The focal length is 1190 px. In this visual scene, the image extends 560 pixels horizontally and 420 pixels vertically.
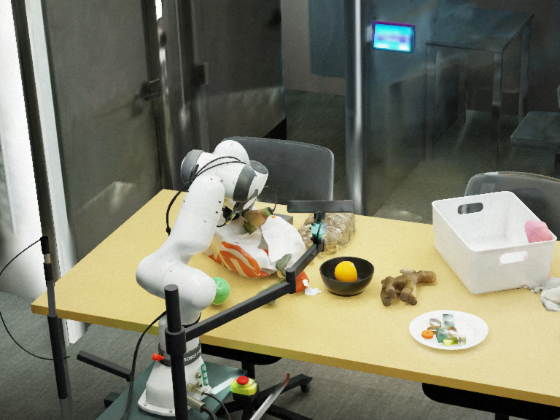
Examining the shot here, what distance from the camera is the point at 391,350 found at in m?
3.391

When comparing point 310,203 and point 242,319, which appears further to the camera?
point 242,319

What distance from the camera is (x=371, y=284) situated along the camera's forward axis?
375.0cm

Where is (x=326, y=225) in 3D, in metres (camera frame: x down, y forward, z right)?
(0.041, 3.113, 0.121)

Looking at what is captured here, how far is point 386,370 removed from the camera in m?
3.321

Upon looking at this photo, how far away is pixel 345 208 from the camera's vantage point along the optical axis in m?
3.095

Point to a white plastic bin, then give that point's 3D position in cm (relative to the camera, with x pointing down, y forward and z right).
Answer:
(485,232), at (7.7, 398.5, 68.8)

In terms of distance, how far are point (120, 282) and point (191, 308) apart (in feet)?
2.224

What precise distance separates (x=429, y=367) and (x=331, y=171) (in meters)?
1.160

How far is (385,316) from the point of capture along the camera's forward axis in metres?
3.563

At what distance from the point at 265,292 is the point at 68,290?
3.459 ft

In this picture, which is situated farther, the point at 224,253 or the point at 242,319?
the point at 224,253

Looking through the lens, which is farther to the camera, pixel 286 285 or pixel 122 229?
pixel 122 229

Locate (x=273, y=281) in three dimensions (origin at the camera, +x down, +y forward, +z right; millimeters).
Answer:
(228, 3788, -20)

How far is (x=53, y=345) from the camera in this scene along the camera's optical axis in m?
3.326

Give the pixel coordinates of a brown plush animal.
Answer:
[407, 284]

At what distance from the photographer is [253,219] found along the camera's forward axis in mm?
3848

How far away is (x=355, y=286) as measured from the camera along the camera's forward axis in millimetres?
3641

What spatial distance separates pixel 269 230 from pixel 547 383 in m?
1.075
